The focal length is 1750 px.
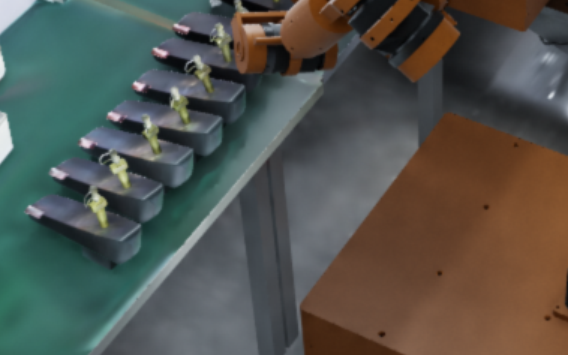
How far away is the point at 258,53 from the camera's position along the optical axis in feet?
8.565

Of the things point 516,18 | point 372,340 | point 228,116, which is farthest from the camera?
point 372,340

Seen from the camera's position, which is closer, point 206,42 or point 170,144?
point 170,144

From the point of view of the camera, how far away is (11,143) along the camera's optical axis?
2.819m

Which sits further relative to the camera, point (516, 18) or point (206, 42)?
point (206, 42)

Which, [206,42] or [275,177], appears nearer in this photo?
[206,42]

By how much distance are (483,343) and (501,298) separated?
4.27 inches

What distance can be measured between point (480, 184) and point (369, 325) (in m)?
0.403

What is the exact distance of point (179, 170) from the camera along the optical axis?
2685mm

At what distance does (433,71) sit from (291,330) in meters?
0.636

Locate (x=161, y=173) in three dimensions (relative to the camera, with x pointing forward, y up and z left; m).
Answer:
(2.697, 0.007, 0.189)

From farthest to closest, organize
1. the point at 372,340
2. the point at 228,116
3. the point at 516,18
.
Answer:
the point at 372,340 → the point at 228,116 → the point at 516,18

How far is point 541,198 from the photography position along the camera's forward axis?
131.68 inches

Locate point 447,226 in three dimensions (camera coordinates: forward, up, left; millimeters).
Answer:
(3311, -93, -309)

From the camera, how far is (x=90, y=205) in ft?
8.465

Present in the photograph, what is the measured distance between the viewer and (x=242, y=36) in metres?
2.628

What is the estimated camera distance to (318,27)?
2442 millimetres

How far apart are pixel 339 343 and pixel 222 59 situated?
2.093 ft

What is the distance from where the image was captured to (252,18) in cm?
265.4

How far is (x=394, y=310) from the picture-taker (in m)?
3.180

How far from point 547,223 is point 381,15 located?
42.90 inches

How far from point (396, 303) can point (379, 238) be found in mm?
159

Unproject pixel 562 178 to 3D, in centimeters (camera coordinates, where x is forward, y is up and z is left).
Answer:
(337.6, -0.3, -53.8)
